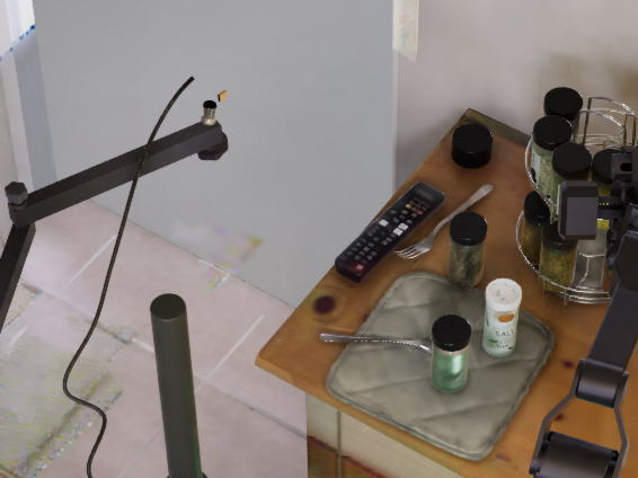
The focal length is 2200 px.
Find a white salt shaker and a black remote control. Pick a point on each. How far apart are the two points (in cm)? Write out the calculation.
White salt shaker: pixel (499, 301), depth ≈ 248.0 cm
Black remote control: pixel (400, 214), depth ≈ 267.0 cm
Difference across the image ≈ 14.6 cm
Depth difference = 267.0 − 248.0 = 19.0 cm
Distance = √(difference across the image² + depth difference²) = √(14.6² + 19.0²) = 24.0 cm
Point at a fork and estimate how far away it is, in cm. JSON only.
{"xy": [428, 242], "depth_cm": 266.5}
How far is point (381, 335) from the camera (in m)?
2.564
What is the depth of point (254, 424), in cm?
357.3
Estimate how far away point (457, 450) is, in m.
2.454
